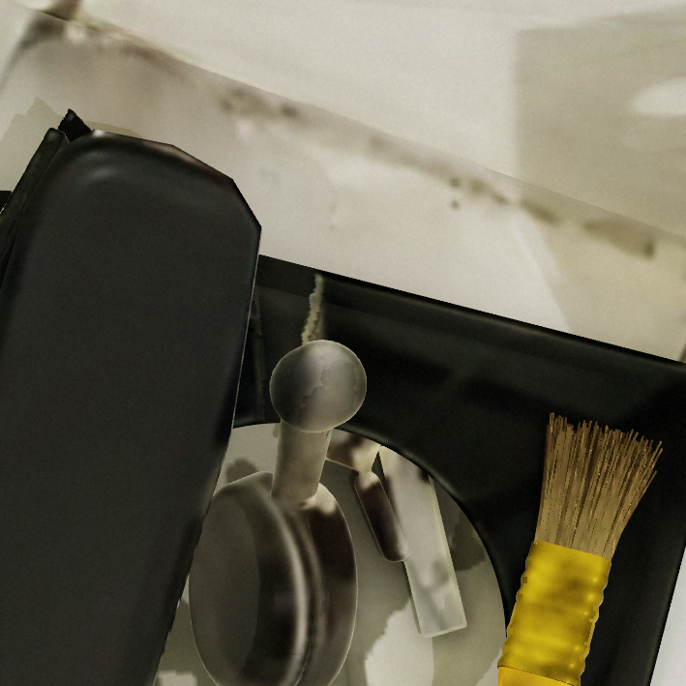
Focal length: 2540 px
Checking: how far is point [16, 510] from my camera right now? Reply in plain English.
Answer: The depth of point [16, 510] is 0.639 meters.
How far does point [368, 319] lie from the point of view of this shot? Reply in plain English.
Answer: The distance from the camera to point [368, 319] is 0.672 meters.
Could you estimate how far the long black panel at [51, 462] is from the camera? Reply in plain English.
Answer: The camera sees the long black panel at [51, 462] at a depth of 0.642 meters.
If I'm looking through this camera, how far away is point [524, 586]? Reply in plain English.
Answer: Relative to the camera, point [524, 586] sits at a depth of 0.628 meters.
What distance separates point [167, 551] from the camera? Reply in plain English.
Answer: The distance from the camera to point [167, 551] is 0.634 meters.
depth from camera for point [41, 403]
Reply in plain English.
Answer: Point [41, 403] lies at roughly 0.647 meters from the camera.
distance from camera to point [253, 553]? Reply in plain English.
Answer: Relative to the camera, point [253, 553] sits at a depth of 0.632 meters.
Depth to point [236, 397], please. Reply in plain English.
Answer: Looking through the camera, point [236, 397] is about 0.645 meters away.
